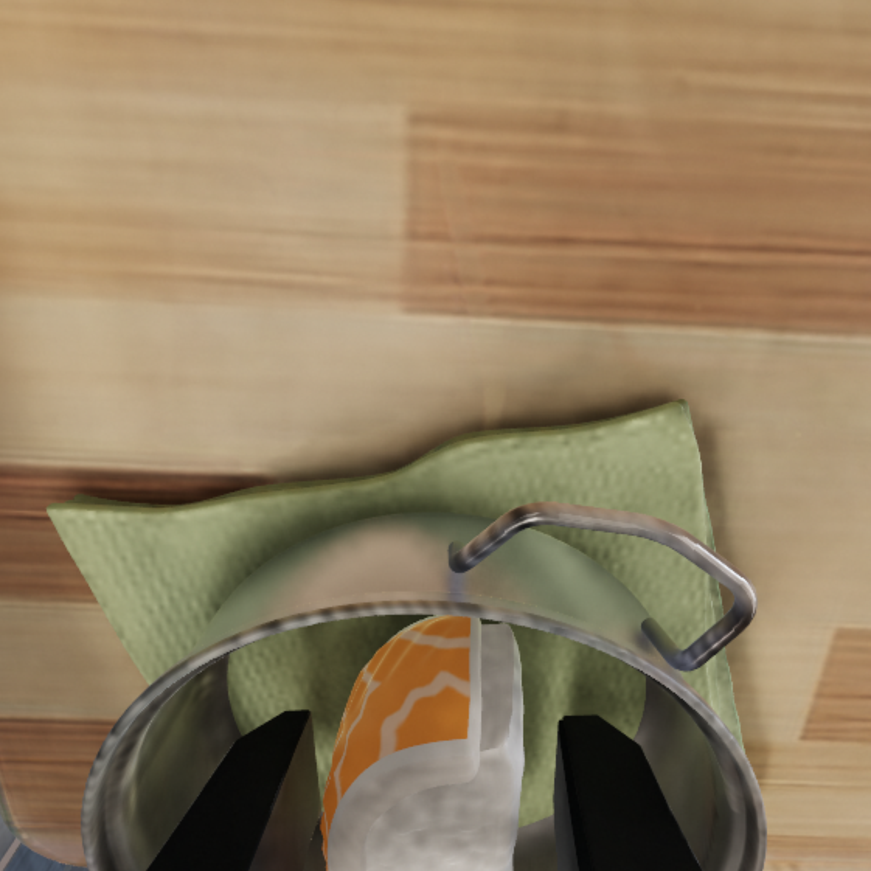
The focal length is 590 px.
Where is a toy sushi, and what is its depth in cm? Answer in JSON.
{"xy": [440, 682], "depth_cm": 8.4}
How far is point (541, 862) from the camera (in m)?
0.121
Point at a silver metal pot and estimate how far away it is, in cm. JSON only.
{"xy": [569, 601], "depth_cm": 8.1}
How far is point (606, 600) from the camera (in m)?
0.087
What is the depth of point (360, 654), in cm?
10.8
